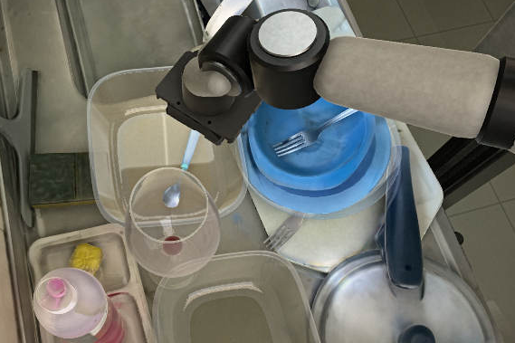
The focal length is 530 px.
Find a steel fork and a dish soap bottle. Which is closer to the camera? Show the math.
Steel fork: at (310, 134), depth ~ 73.6 cm
Dish soap bottle: at (102, 328), depth ~ 52.4 cm
Compare the depths: 52.4 < 73.6
Closer to the camera: dish soap bottle
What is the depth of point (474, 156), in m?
1.11
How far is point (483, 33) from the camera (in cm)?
207.4
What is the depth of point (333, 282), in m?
0.69
